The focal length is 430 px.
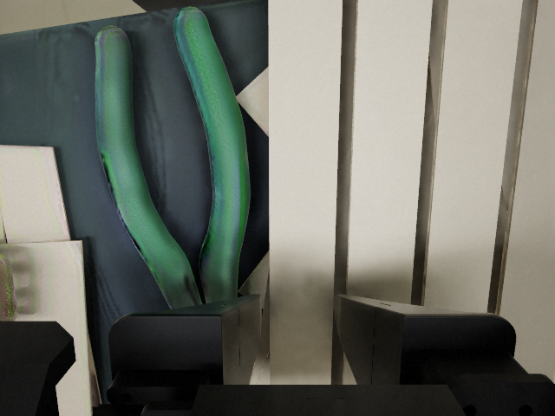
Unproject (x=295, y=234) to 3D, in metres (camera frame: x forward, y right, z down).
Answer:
(0.171, 0.007, 0.011)

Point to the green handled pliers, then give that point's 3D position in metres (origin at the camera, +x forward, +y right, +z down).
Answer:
(226, 133), at (0.167, -0.020, -0.029)

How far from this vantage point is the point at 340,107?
17.3cm

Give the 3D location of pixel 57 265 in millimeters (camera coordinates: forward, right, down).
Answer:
(188, -96, 25)

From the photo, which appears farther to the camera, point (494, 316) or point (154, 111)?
point (154, 111)

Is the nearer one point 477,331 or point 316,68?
point 477,331

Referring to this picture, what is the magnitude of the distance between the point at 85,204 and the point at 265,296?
0.089 meters

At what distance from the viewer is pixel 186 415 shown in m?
0.093

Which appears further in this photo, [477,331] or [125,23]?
[125,23]

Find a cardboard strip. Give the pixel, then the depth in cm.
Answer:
(291, 193), 16.8 cm

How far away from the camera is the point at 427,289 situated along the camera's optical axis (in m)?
0.176

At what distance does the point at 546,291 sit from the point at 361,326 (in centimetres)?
9.0

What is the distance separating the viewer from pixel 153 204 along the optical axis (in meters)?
0.183

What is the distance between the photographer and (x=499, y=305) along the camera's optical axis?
7.10 inches

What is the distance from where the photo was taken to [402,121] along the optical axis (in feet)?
0.530

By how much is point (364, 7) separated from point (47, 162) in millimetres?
141

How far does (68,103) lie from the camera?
17.9 centimetres

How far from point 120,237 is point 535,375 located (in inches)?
6.38

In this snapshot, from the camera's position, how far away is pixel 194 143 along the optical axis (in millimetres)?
183
